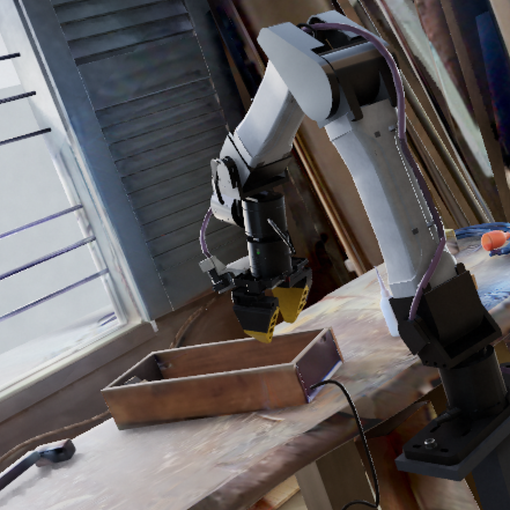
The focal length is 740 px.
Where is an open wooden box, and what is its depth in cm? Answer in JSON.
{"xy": [169, 392], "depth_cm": 108.6}
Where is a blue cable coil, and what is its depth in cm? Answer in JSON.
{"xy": [489, 244], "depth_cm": 137.9}
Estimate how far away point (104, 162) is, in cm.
182.6
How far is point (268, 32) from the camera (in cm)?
75.1
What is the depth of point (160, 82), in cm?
190.0
